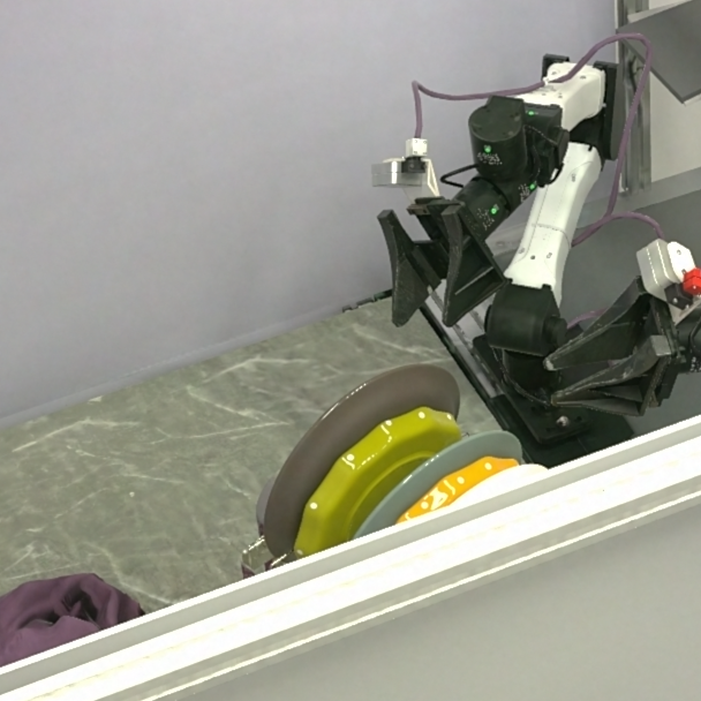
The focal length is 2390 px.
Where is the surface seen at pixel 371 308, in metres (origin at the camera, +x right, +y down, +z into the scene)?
(0.027, -0.053, 2.990)

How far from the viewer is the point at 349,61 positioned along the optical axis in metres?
2.820

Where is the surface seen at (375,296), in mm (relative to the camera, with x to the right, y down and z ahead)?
(31, -68, 3025)

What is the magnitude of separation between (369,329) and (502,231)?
9.44 inches

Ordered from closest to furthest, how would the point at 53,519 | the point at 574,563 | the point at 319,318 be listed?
the point at 574,563
the point at 53,519
the point at 319,318

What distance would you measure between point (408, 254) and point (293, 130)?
366mm

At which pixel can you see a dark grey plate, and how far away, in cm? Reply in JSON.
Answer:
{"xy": [344, 431], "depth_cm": 208.9}

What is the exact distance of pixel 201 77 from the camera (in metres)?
2.746

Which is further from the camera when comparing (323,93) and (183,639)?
(323,93)

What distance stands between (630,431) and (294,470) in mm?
783

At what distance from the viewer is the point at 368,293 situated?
10.038 feet

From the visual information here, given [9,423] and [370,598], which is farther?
[9,423]

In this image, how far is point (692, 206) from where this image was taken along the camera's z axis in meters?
3.074

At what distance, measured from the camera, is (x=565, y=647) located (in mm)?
1642

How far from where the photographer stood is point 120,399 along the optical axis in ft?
9.549

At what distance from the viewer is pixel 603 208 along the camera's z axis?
3.087 metres

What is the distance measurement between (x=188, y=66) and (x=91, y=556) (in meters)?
0.570

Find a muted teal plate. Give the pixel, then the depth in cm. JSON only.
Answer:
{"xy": [498, 438], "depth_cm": 209.0}

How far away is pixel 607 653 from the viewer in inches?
65.47
